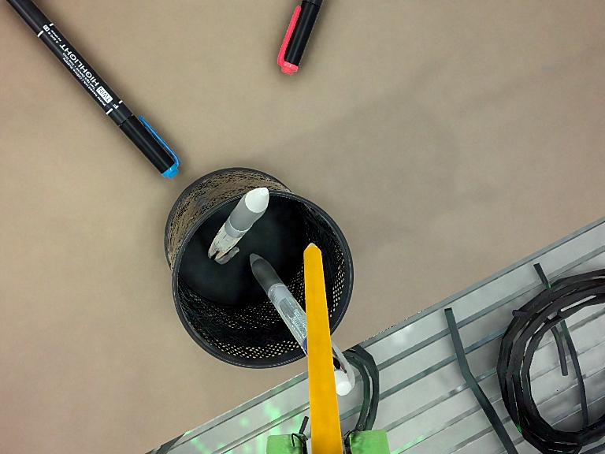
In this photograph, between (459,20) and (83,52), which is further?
(459,20)

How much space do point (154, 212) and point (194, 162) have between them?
0.036 m

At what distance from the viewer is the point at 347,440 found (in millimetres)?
147

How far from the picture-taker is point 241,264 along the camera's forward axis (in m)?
0.420

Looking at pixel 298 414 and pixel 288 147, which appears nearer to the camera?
pixel 288 147

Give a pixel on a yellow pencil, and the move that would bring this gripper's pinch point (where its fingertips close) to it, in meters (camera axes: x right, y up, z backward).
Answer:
(320, 381), offset (-0.001, 0.014, -0.029)

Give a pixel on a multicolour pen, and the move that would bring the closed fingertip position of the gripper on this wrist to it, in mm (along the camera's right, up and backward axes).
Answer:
(232, 225), offset (-37, 54, -166)

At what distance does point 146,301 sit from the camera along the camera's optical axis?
41.4 cm

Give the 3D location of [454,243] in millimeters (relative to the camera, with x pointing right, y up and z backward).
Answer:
(94, -11, -449)

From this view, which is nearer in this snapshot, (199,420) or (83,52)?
(83,52)

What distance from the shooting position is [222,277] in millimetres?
419

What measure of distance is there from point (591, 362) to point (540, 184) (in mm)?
277

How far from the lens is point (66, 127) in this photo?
0.387 meters

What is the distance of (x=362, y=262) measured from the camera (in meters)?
0.438

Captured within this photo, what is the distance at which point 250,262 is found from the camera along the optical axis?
407 millimetres

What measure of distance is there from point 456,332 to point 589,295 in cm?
12.7

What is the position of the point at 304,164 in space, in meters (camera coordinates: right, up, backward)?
(0.001, 0.036, -0.419)

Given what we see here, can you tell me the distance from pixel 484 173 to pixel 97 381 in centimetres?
26.2

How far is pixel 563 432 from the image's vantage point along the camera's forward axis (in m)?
0.647
